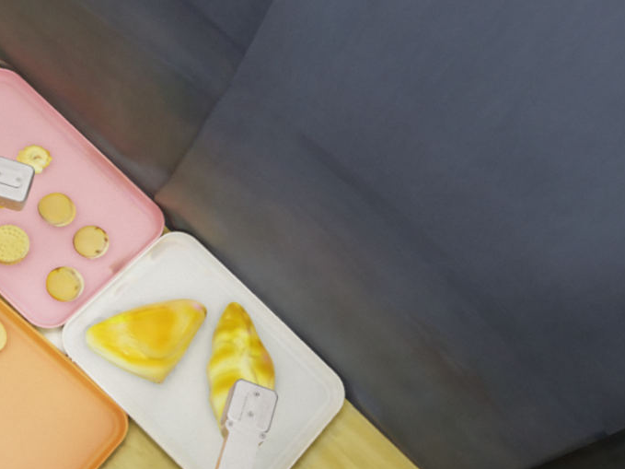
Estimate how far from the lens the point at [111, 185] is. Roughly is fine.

Maybe 123cm.

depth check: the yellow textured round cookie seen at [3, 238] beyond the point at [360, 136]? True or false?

True

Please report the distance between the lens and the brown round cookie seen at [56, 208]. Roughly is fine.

Roughly 119cm from the viewpoint.

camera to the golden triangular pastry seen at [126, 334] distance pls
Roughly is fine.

About 112cm.

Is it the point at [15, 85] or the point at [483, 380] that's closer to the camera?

the point at [483, 380]

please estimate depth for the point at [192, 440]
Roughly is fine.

114cm, roughly.

